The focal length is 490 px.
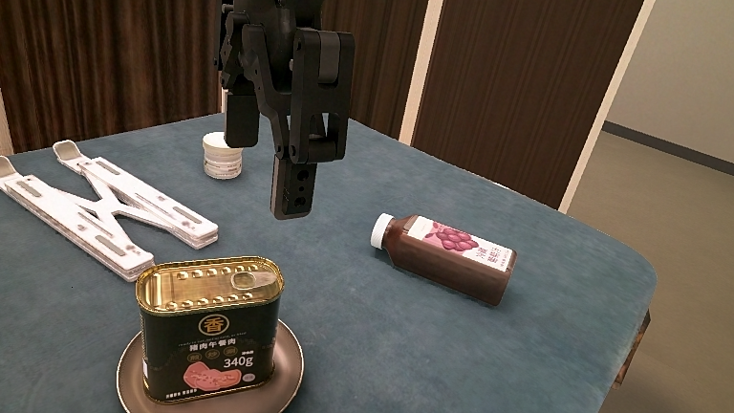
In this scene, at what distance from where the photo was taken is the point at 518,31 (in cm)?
124.3

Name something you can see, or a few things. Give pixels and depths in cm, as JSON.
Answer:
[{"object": "white folding laptop stand", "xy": [166, 209], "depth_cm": 55.4}, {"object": "can", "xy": [236, 326], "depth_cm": 34.4}, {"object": "small white jar", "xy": [214, 162], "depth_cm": 65.2}, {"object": "juice bottle", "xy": [427, 248], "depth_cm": 52.8}]

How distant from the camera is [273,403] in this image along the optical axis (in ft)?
1.228

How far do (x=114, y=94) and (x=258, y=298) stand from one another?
2.867 ft

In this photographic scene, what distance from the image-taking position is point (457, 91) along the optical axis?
4.370 feet

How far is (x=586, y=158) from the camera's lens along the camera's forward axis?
1357mm

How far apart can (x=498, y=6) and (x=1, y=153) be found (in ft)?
3.892

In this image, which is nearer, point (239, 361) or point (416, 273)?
point (239, 361)

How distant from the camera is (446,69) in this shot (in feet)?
4.285

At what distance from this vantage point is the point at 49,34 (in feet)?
3.123

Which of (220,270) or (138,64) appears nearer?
(220,270)

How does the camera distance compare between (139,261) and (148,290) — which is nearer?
(148,290)

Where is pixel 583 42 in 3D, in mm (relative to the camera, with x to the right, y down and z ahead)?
(541, -410, 1229)

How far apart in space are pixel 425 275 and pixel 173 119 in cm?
76.8

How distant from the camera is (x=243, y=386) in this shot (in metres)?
0.378

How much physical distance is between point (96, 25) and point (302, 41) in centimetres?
94.3

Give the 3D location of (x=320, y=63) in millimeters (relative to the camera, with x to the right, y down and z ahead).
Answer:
(-20, -61, 211)

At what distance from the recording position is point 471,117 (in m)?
1.362
